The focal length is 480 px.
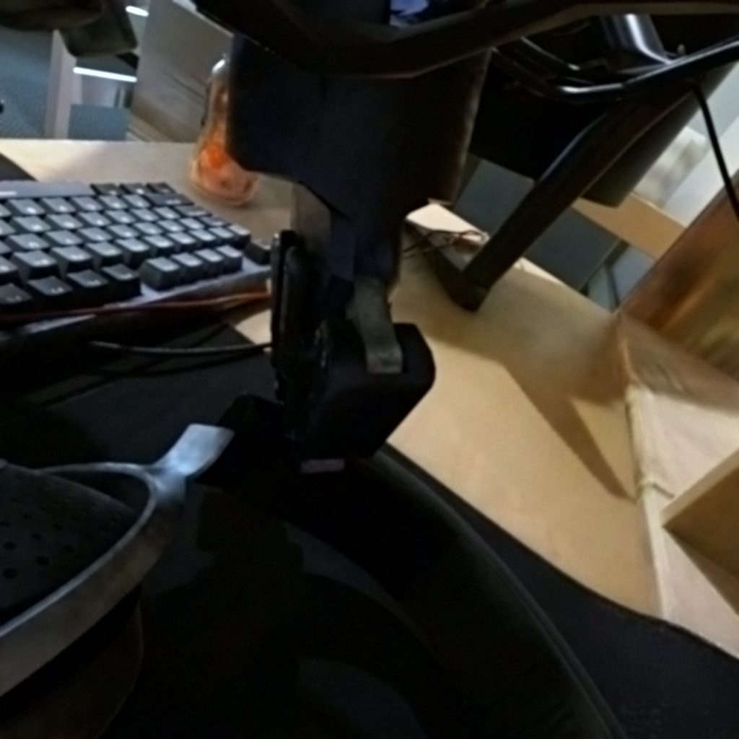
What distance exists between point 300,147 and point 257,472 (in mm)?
112

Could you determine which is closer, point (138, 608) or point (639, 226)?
point (138, 608)

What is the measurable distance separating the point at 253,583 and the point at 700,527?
31.1 centimetres

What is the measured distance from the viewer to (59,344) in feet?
0.755

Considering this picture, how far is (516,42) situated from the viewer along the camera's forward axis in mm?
174

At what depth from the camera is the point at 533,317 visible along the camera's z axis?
0.649 meters

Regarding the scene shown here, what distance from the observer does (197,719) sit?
157mm

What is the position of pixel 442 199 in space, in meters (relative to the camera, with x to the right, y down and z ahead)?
(0.021, -0.048, 0.137)

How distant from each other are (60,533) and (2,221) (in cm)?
23.1

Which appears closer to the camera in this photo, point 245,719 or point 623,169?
point 245,719

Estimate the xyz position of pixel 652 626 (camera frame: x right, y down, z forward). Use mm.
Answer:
(155, 141, 266)

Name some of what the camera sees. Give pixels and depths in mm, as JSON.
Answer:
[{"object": "black cable", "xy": [708, 120], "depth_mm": 373}, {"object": "red cable", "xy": [92, 312], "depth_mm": 226}]

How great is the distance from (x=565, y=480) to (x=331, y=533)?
245 mm

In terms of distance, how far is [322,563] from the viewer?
22.0cm

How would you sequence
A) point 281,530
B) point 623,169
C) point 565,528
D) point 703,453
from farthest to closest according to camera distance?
point 623,169 → point 703,453 → point 565,528 → point 281,530

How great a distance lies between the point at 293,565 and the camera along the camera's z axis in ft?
0.699

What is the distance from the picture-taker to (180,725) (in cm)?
15.4

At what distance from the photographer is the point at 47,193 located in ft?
0.989
